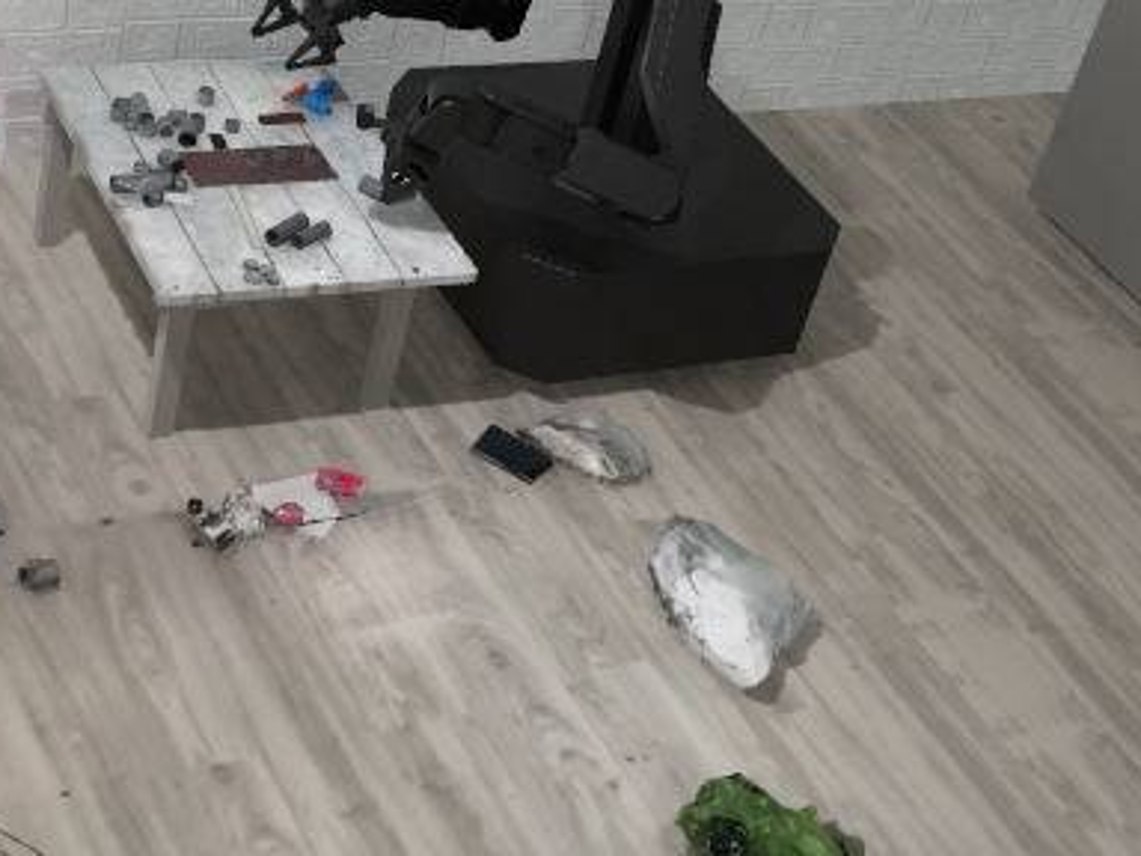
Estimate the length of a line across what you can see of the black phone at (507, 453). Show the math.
Actual span ≈ 11.4 cm
Opposite edges: (480, 437), (543, 474)
Span in pixels = √((543 − 480)² + (474 − 437)²) = 73 px
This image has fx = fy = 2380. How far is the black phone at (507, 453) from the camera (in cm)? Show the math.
Distance = focal length × actual span / span in pixels = 2380 × 11.4 / 73 = 371.7 cm
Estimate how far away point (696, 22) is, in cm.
340.7
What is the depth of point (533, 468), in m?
3.59
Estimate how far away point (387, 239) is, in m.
3.48
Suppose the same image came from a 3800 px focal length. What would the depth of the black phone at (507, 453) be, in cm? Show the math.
Distance = focal length × actual span / span in pixels = 3800 × 11.4 / 73 = 593.4 cm
